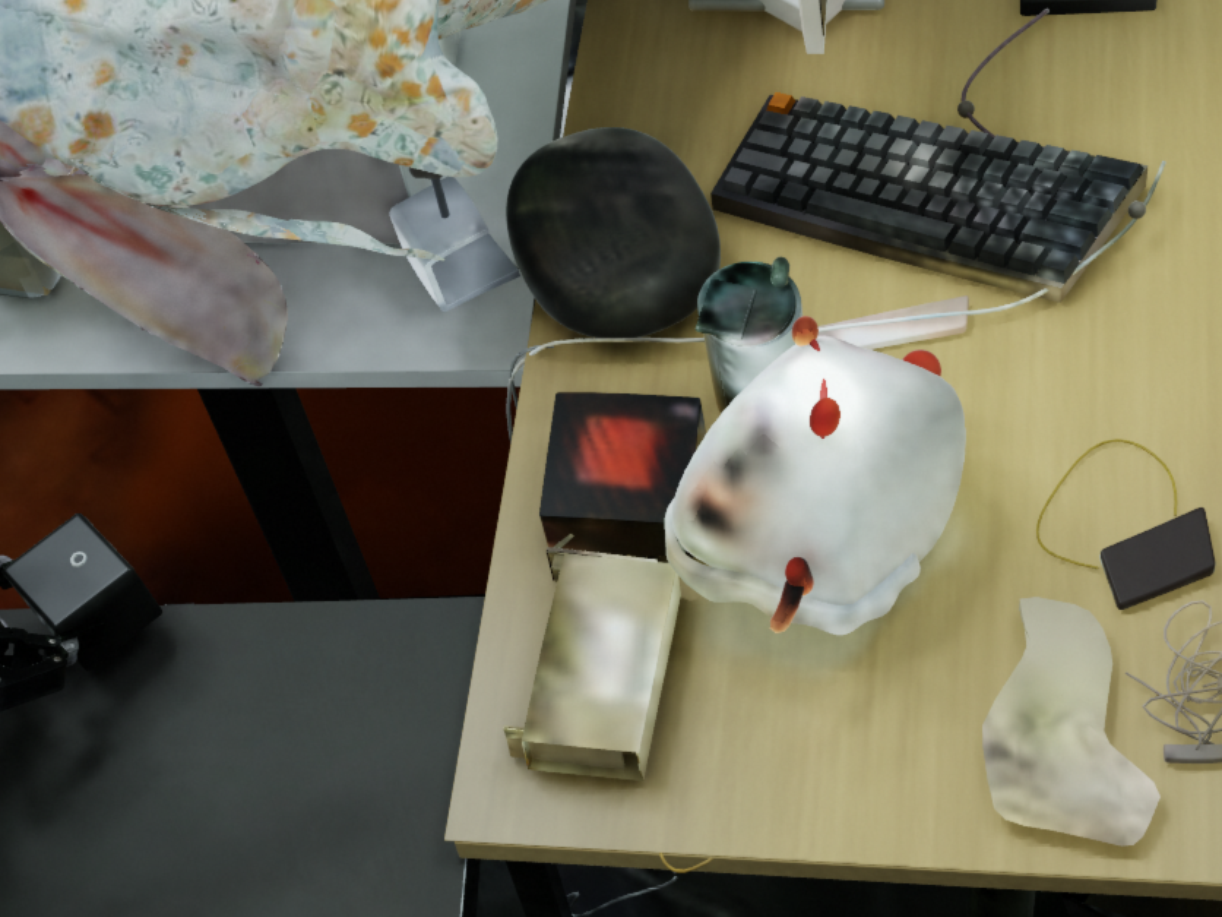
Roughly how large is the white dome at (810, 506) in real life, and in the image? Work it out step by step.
True size ≈ 20.8 cm
Endpoints: (759, 609), (887, 353)
Size in pixels = √((887 - 759)² + (609 - 353)²) = 286 px
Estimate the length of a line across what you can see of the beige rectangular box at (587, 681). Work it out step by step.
True size ≈ 16.8 cm
Endpoints: (569, 773), (613, 554)
Size in pixels = √((613 - 569)² + (773 - 554)²) = 223 px
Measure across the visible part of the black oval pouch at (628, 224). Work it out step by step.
True size ≈ 16.5 cm
Endpoints: (523, 277), (701, 188)
Size in pixels = √((701 - 523)² + (277 - 188)²) = 199 px
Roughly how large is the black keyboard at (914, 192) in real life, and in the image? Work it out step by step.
True size ≈ 32.5 cm
Endpoints: (734, 154), (1110, 235)
Size in pixels = √((1110 - 734)² + (235 - 154)²) = 385 px
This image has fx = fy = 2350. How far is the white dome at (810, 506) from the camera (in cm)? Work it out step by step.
Depth = focal length × true size / size in pixels = 2350 × 20.8 / 286 = 170.9 cm
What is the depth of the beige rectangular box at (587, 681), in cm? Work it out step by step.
Depth = focal length × true size / size in pixels = 2350 × 16.8 / 223 = 177.0 cm
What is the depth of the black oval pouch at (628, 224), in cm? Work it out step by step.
Depth = focal length × true size / size in pixels = 2350 × 16.5 / 199 = 194.8 cm
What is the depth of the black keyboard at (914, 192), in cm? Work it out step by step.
Depth = focal length × true size / size in pixels = 2350 × 32.5 / 385 = 198.4 cm
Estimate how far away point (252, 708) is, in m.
1.804
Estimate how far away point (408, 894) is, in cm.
170.7
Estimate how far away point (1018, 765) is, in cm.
168.4
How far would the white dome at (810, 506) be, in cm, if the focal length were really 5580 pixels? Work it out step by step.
Depth = focal length × true size / size in pixels = 5580 × 20.8 / 286 = 405.8 cm
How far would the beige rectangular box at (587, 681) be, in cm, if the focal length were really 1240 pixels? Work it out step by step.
Depth = focal length × true size / size in pixels = 1240 × 16.8 / 223 = 93.4 cm
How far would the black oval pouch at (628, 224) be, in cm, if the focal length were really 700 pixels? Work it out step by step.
Depth = focal length × true size / size in pixels = 700 × 16.5 / 199 = 58.0 cm
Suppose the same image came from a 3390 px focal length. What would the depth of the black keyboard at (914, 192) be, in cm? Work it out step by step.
Depth = focal length × true size / size in pixels = 3390 × 32.5 / 385 = 286.2 cm
